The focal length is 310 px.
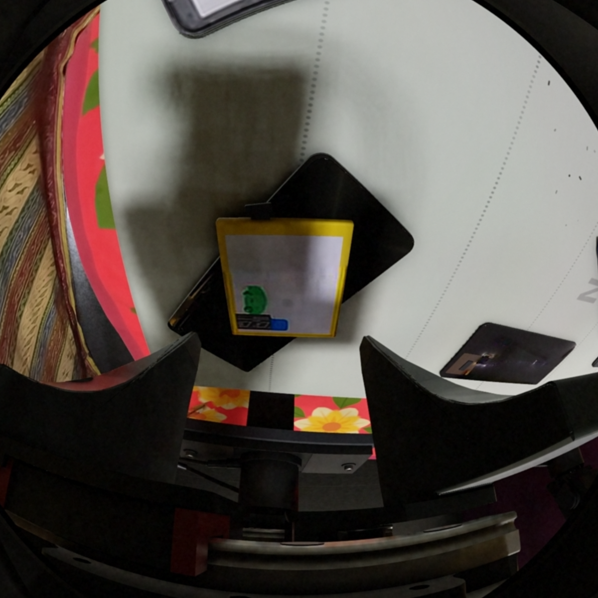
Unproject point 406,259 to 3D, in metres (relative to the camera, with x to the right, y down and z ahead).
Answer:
(0.059, -0.022, 0.164)

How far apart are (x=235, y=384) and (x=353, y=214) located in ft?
0.567

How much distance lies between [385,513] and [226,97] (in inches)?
6.05

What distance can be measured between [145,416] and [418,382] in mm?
87

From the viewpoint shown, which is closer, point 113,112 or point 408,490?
point 408,490

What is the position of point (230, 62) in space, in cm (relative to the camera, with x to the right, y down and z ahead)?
(-2.7, -9.4, 9.8)

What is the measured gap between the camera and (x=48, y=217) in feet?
0.989

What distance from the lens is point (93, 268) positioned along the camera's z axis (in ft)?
1.238

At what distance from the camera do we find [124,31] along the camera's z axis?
0.272 ft

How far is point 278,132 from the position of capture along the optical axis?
0.394ft

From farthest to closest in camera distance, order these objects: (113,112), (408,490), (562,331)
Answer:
(562,331) > (113,112) > (408,490)

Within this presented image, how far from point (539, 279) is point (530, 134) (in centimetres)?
10.3

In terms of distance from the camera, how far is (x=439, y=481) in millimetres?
67

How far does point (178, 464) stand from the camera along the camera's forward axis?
32.1cm

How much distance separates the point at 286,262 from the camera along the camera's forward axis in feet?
0.509

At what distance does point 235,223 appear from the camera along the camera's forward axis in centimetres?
14.0

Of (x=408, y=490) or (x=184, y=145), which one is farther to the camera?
(x=184, y=145)
